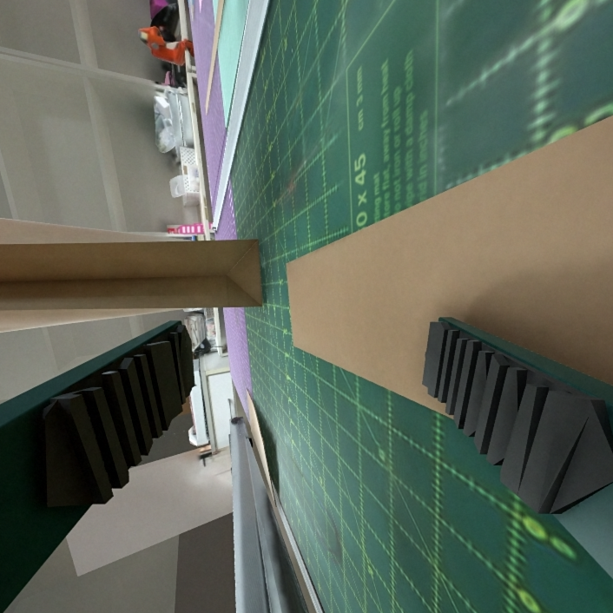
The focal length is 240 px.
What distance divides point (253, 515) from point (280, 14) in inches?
21.34

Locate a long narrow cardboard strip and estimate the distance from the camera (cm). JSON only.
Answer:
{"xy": [220, 2], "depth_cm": 35.0}

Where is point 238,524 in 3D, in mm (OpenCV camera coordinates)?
(-96, 307, 318)

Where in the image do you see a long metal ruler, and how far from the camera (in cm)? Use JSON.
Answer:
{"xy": [252, 48], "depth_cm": 23.9}

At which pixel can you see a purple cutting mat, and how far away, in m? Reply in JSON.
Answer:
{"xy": [204, 34], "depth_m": 0.534}

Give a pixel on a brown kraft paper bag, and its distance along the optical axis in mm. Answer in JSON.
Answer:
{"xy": [61, 292], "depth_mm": 236}

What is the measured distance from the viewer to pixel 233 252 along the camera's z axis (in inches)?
11.48

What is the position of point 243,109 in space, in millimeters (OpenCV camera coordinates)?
(-77, -235, 295)

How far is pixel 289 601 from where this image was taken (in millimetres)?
246

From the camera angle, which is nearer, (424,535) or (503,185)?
(503,185)

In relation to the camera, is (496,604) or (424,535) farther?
(424,535)

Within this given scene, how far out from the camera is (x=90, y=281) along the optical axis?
0.252m

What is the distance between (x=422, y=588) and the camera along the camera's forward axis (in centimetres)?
10.7

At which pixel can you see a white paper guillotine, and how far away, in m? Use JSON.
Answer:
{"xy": [260, 576], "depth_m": 0.259}

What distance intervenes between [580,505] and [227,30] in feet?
1.740

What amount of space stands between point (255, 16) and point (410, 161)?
9.51 inches

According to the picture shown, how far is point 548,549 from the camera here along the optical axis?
6.5cm

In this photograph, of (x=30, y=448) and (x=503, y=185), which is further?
(x=503, y=185)

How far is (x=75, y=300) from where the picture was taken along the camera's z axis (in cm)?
23.4

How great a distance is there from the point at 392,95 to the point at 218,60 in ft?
1.638

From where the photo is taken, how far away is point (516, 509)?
0.233 ft

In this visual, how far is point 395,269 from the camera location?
0.338ft
